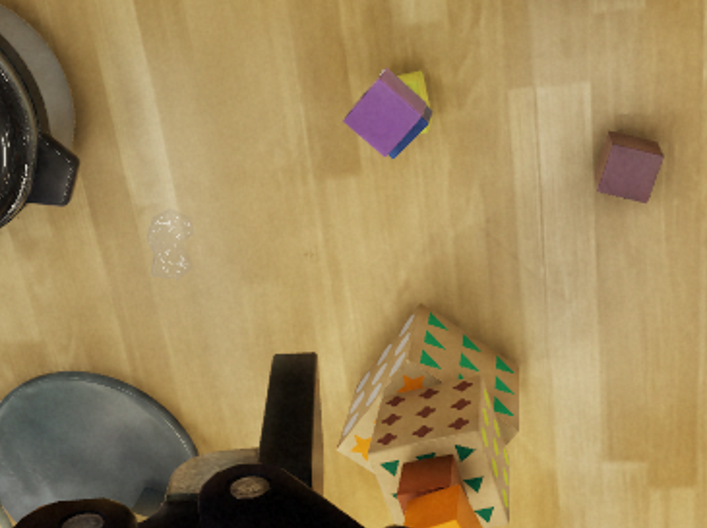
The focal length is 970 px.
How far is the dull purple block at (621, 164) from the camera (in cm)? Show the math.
Physical size ≈ 2.9 cm
Endpoints: (600, 157), (656, 176)
Size in pixels = √((656 - 600)² + (176 - 157)²) = 59 px
Depth = focal length × physical size / size in pixels = 970 × 2.9 / 59 = 47.7 cm
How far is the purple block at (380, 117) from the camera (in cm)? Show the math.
Physical size ≈ 3.3 cm
Endpoints: (362, 139), (408, 86)
Size in pixels = √((408 - 362)² + (139 - 86)²) = 70 px
Depth = focal length × physical size / size in pixels = 970 × 3.3 / 70 = 45.7 cm
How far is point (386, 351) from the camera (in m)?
0.56
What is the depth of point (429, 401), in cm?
47.9
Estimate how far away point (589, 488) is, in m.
0.59
